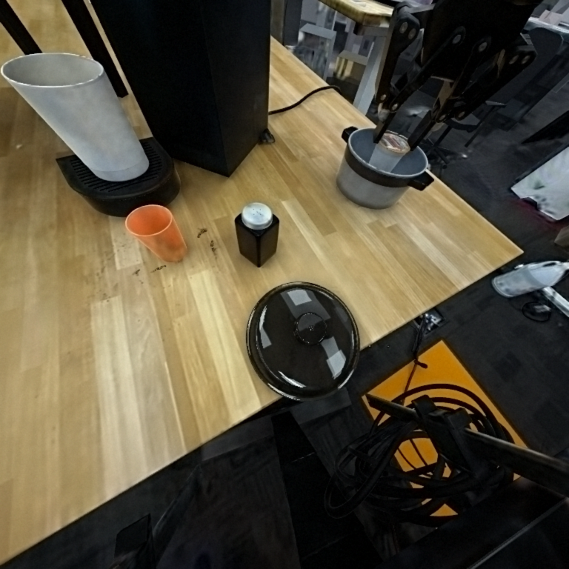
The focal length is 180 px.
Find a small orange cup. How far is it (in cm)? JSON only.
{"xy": [146, 224], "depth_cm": 19.0}
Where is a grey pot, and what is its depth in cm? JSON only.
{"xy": [360, 179], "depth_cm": 26.5}
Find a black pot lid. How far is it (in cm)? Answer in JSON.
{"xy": [304, 346], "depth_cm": 17.2}
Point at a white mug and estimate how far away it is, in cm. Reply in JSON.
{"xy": [58, 89], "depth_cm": 14.5}
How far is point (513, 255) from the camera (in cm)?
29.0
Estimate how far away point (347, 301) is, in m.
0.219
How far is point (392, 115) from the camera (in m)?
0.220
